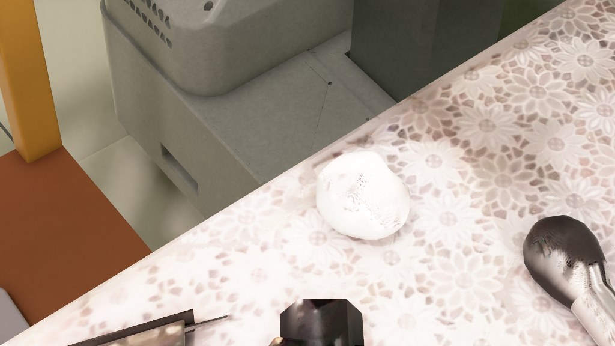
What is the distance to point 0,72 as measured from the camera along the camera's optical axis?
97.5 cm

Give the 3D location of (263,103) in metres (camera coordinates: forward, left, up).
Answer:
(1.331, 0.048, 0.076)

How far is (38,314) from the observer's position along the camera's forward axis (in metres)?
0.959

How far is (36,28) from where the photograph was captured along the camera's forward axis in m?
0.952

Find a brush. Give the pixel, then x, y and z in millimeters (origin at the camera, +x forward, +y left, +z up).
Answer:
[558, 271], at (581, -120, -47)

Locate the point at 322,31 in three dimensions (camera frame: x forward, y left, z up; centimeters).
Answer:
(137.8, -1.7, 16.0)

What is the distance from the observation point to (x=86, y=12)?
5.810 ft

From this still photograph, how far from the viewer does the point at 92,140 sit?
1.622 metres

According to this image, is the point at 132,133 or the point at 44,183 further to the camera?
the point at 132,133

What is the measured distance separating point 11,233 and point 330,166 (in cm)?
47.6

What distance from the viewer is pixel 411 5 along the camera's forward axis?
122.3 cm

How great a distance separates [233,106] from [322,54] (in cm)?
12.7

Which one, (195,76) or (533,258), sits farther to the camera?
(195,76)

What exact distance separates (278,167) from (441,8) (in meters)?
0.237

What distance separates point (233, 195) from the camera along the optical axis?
1343 millimetres

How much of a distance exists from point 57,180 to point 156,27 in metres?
0.321

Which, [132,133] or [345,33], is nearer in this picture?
[345,33]

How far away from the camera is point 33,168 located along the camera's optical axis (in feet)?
3.443

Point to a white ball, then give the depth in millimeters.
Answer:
(367, 183), 595 millimeters
